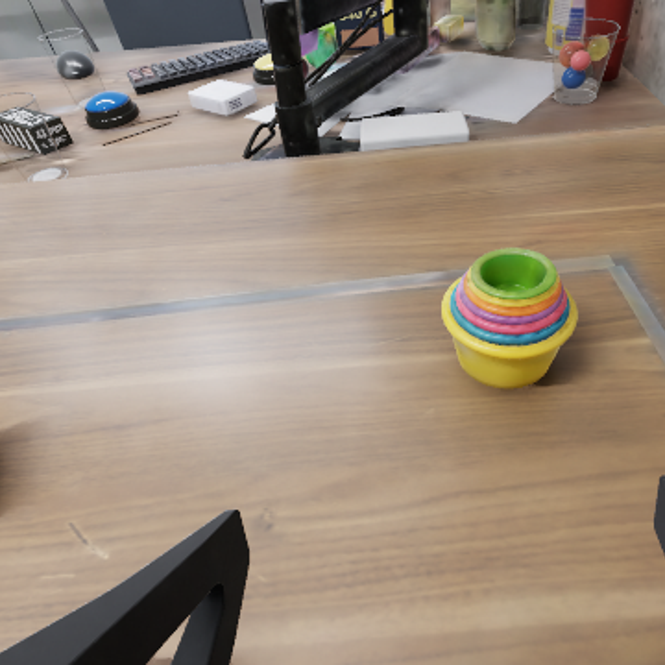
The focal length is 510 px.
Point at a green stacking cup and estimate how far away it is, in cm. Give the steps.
Location: (490, 270)
Opposite edges: (471, 273), (557, 273)
Apparent size = 557 - 471 = 86 px
Physical size: about 5.1 cm
Distance from the camera = focal length * physical size / apparent size = 510 * 5.1 / 86 = 30.2 cm
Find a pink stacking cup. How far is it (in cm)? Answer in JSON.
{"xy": [545, 324], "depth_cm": 30.6}
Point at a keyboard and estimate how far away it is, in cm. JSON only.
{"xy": [228, 61], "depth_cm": 103.0}
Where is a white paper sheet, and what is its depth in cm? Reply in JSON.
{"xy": [514, 93], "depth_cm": 84.5}
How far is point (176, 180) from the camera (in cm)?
59.9
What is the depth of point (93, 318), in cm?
42.9
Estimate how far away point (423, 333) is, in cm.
38.9
